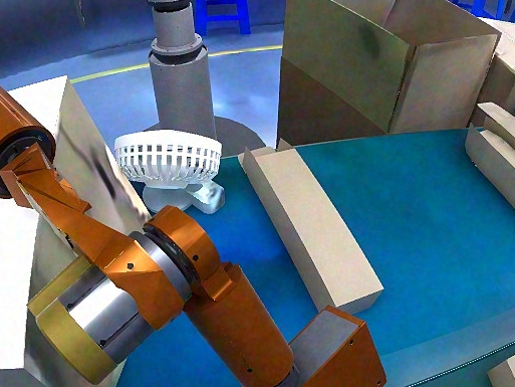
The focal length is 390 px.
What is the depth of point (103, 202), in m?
0.439
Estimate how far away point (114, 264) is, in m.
0.189
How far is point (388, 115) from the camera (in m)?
0.709
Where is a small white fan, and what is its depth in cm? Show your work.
Position in the image: (165, 178)
Edges: (122, 171), (217, 171)
Size in pixels = 217 - 122 = 95 px
Real size ≈ 12.3 cm
Depth = focal length * real size / size in pixels = 390 * 12.3 / 95 = 50.5 cm
